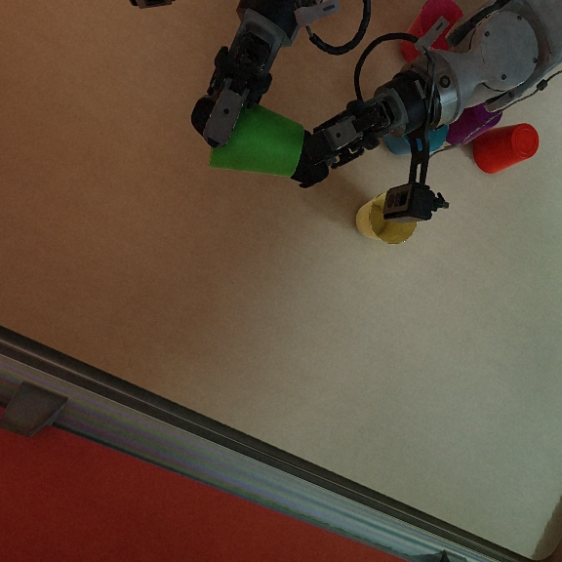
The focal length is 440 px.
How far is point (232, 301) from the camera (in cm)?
62.9
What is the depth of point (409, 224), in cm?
63.6
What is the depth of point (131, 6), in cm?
55.9
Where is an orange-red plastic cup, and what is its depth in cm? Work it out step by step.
Location: (503, 147)
Opposite edges: (497, 128), (514, 164)
Apparent size = √((514 - 497)² + (164 - 128)²) = 40 px
Physical size ≈ 6.4 cm
Distance from the camera = focal length · physical size / apparent size = 440 · 6.4 / 40 = 70.4 cm
